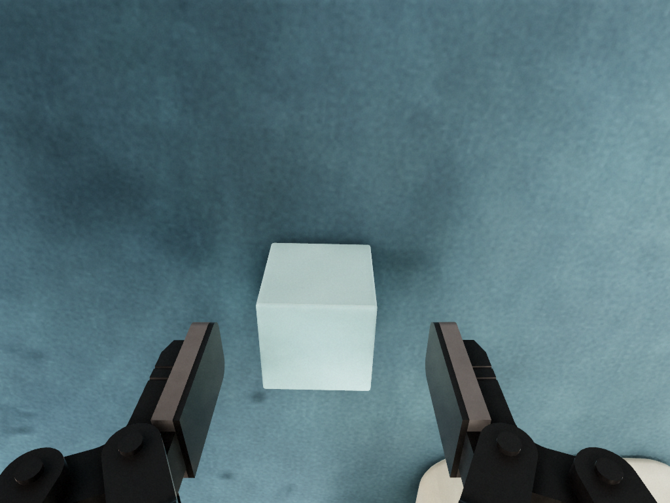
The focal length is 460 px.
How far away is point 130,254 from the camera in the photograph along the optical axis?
0.168m

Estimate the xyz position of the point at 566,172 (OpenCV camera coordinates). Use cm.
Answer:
(7.6, -2.6, 15.0)

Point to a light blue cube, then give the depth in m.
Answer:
[298,304], 0.134 m

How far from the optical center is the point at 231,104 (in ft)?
0.459

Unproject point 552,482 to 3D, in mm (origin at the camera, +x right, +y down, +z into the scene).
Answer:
(46, 48, 96)

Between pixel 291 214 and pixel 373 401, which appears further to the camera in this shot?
pixel 373 401

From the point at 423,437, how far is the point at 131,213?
16.4 cm

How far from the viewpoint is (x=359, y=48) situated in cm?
13.1

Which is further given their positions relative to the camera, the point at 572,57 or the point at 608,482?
the point at 572,57

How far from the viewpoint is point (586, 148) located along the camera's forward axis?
14.6cm

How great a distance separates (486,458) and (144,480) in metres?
0.069

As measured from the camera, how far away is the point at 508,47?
131 millimetres

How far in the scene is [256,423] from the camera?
0.216 meters

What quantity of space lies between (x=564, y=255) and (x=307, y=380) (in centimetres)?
10.2

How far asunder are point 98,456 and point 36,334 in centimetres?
11.3

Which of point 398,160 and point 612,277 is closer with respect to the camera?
point 398,160

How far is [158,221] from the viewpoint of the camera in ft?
0.528

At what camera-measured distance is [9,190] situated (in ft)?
0.509
